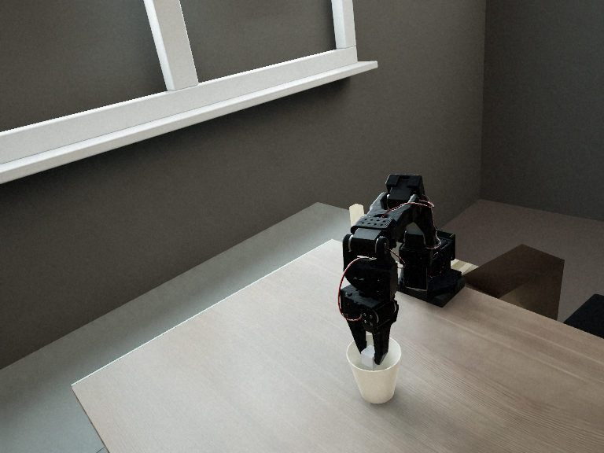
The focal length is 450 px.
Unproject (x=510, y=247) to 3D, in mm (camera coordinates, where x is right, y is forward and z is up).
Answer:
(1056, 2294, -106)

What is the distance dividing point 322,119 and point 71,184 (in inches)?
36.52

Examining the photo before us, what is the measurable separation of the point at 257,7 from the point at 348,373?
46.66 inches

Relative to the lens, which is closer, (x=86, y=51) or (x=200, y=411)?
(x=200, y=411)

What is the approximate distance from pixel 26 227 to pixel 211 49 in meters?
0.700

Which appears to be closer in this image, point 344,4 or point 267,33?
point 267,33

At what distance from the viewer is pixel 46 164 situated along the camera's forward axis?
985 mm

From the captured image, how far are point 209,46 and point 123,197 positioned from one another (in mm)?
504

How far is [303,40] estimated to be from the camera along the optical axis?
1568 mm

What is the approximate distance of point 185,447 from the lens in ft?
1.940

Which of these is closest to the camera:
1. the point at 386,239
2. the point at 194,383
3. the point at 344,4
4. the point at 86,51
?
the point at 386,239

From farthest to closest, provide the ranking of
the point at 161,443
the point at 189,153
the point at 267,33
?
the point at 267,33 → the point at 189,153 → the point at 161,443

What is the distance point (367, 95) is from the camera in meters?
1.873

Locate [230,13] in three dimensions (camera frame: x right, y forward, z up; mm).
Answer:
(-213, 1351, 636)

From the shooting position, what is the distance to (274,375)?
687mm

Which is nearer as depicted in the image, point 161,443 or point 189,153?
point 161,443

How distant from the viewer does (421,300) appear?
2.634ft

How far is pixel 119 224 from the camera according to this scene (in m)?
1.256

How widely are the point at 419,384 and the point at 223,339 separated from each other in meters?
0.336

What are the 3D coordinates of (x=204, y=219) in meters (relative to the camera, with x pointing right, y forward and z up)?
(-0.311, 1.448, 0.021)

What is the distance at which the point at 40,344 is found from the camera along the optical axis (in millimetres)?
1178

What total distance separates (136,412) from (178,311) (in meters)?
0.590

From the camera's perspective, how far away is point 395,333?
0.734 meters
